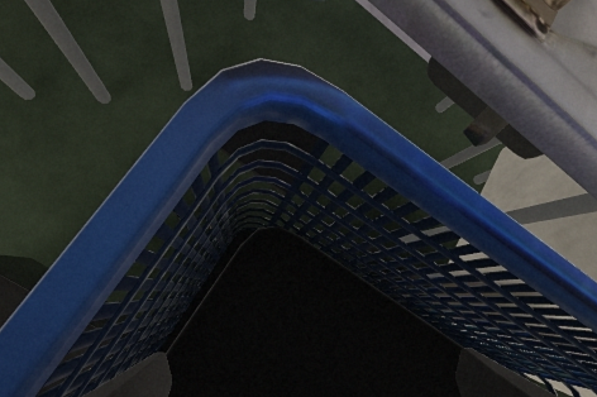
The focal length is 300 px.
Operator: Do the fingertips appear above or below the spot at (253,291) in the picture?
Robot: The fingertips appear below the spot at (253,291) in the picture.
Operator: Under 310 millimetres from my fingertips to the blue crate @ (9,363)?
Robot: yep
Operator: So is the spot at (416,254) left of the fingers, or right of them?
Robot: From what I can see, right.
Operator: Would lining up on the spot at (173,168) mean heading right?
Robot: nope
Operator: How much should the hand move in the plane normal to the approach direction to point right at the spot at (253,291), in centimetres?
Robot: To line the gripper up with the spot at (253,291) in its own frame, it should move 6.8 centimetres left and 11.5 centimetres down.
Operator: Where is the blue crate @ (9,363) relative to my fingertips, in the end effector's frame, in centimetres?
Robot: It's 13.5 centimetres left, 2.3 centimetres down and 2.4 centimetres forward.
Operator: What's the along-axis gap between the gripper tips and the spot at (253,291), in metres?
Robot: That'd be 0.224 metres.
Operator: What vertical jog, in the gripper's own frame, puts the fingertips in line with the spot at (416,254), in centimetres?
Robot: In gripper coordinates, the vertical correction needed to align with the spot at (416,254) is 5.3 centimetres down.
